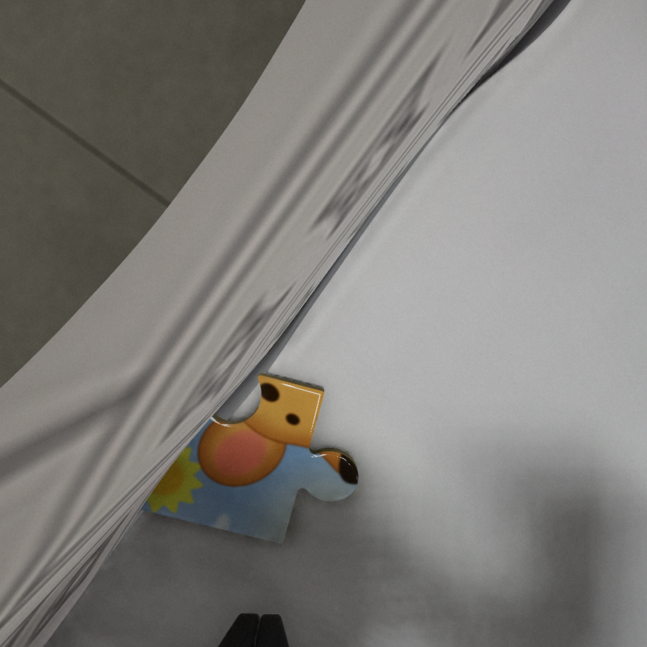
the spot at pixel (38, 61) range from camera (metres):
0.808
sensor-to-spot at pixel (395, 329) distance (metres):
0.121
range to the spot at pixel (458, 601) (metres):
0.132
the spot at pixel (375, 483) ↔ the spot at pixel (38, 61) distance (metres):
0.939
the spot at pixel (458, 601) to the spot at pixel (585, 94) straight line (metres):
0.127
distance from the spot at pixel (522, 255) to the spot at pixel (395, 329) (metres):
0.034
